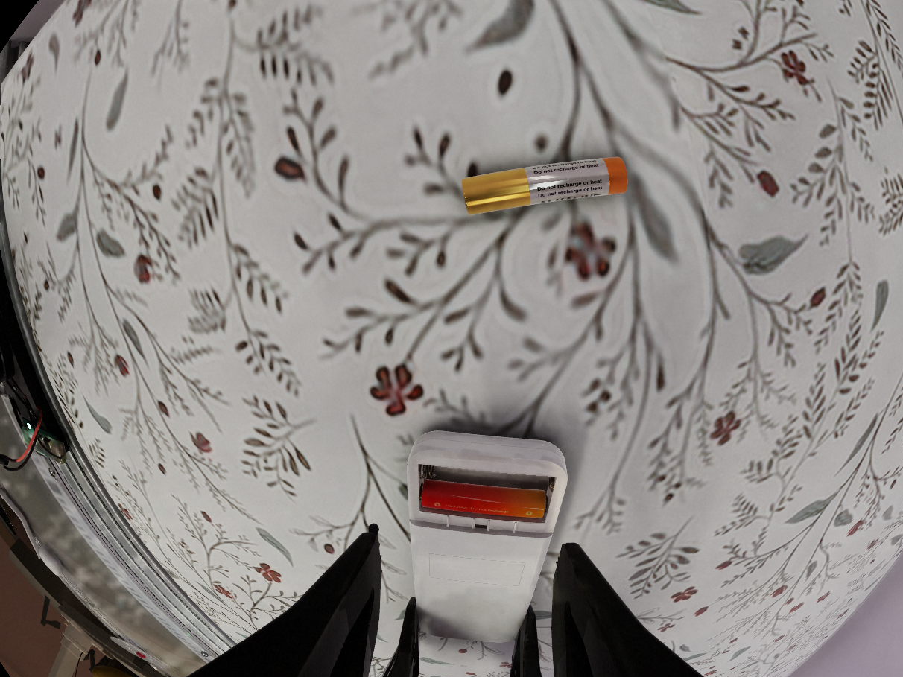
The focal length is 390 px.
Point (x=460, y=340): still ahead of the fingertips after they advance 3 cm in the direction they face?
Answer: Yes.
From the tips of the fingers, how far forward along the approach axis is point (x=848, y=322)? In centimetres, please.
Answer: Approximately 5.1 cm.
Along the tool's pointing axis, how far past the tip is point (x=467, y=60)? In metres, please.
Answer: Point (x=467, y=60): 0.052 m.
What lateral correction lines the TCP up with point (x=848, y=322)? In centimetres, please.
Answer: Best guess: 15.5 cm right.
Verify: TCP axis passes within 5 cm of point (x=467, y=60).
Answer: No.
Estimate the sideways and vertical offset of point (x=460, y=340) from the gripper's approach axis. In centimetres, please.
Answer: It's 0.5 cm left and 3.9 cm up in the gripper's frame.
